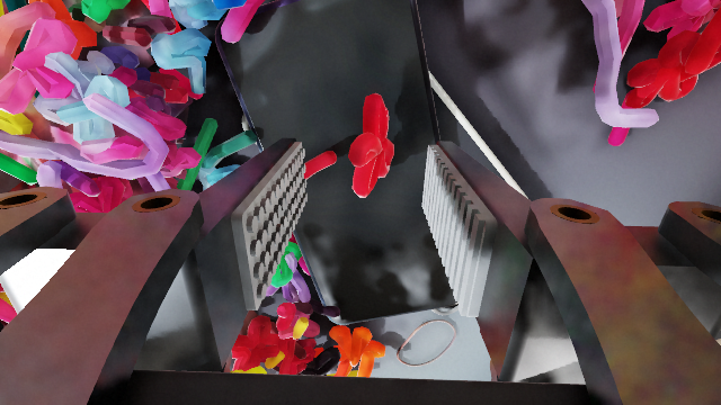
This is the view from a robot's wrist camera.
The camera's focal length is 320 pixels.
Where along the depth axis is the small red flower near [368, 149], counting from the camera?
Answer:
Somewhere near 11.0 cm.
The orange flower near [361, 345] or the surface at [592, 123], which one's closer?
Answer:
Looks like the surface at [592, 123].
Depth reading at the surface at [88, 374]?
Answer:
Approximately 2.1 cm.
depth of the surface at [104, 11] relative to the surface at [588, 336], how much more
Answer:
8.6 cm more distance.
